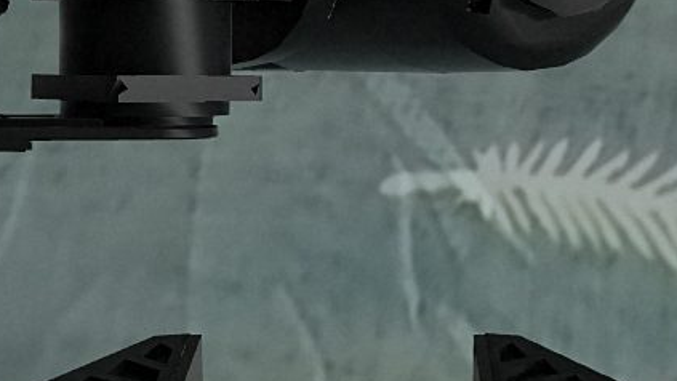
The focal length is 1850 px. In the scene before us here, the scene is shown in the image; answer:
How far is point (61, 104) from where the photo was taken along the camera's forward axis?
444mm

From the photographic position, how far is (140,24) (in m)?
0.428

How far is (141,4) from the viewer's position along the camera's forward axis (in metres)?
0.428

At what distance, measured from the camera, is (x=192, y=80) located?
0.433m

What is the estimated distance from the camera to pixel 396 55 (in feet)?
1.589

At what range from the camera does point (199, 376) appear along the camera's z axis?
6.73 inches
